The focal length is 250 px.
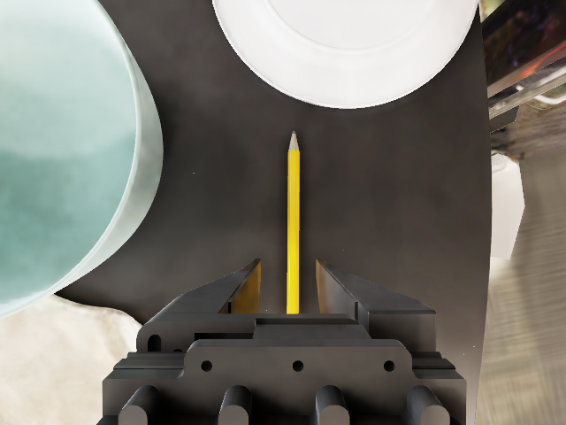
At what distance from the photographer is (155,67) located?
0.575ft

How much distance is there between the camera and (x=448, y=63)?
17.9cm

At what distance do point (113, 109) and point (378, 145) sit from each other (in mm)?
186

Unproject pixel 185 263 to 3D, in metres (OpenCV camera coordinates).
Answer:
(-0.069, 0.036, 0.175)

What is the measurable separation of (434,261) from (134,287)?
213 mm

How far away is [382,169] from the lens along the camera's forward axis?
0.583 ft

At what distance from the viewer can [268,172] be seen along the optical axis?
6.94 inches

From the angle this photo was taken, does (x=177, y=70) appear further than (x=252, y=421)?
Yes

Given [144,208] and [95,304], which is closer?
[144,208]

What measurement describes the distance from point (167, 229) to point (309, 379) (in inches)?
5.93

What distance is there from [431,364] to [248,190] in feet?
0.463

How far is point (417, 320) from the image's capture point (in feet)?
0.238

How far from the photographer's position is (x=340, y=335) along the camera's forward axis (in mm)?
62

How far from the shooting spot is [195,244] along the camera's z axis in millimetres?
175

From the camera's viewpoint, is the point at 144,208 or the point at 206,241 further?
the point at 206,241

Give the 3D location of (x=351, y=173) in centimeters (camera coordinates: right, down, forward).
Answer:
(4.9, -2.8, 17.7)

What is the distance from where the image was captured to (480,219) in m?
0.179
